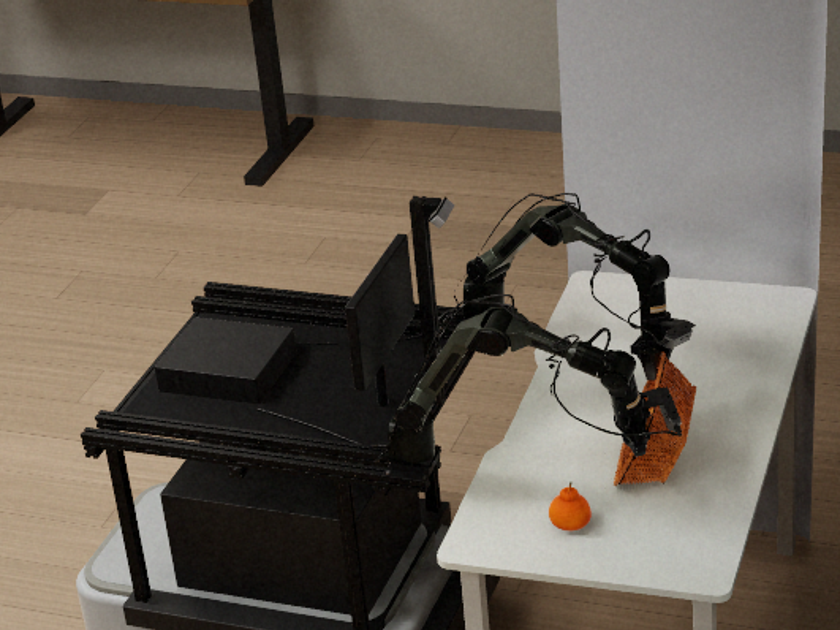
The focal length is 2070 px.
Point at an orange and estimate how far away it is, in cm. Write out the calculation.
Position in the image: (560, 515)
Edges: (556, 497), (585, 526)
Size in pixels = √((585 - 556)² + (526 - 497)²) = 41 px
Actual size ≈ 8.3 cm
Distance = focal length · actual size / size in pixels = 2070 · 8.3 / 41 = 419.0 cm
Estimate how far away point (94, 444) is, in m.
4.653
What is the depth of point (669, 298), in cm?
497.6
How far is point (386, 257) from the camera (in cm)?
452.4
